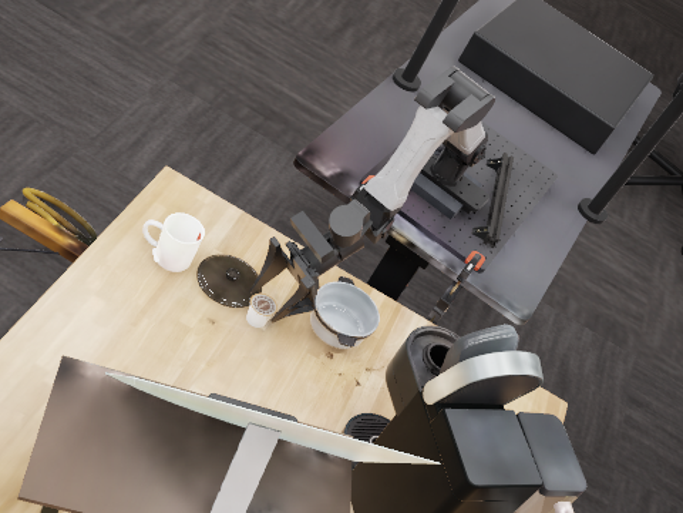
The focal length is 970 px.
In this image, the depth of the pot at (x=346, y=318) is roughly 1.80 m.
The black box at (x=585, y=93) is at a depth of 2.37 m.
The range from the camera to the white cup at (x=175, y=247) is 1.66 m.
